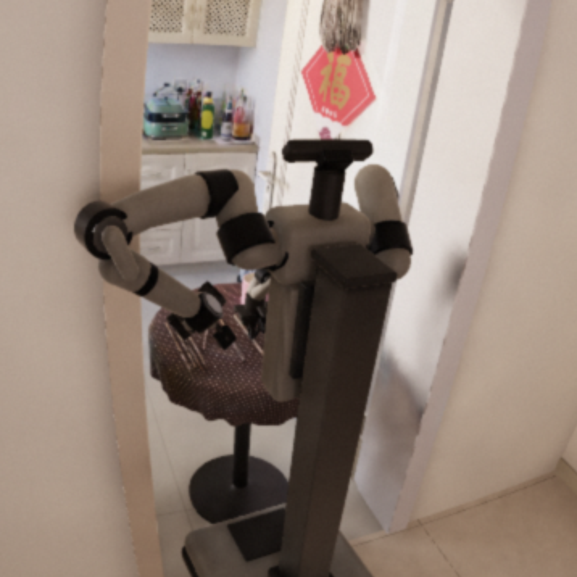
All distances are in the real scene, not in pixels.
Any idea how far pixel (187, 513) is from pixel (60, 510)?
~67 cm

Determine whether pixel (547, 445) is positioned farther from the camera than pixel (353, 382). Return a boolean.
True

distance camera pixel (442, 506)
~207 cm

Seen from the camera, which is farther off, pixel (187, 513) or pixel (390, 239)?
Pixel (187, 513)

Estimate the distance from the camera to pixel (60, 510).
~140 cm

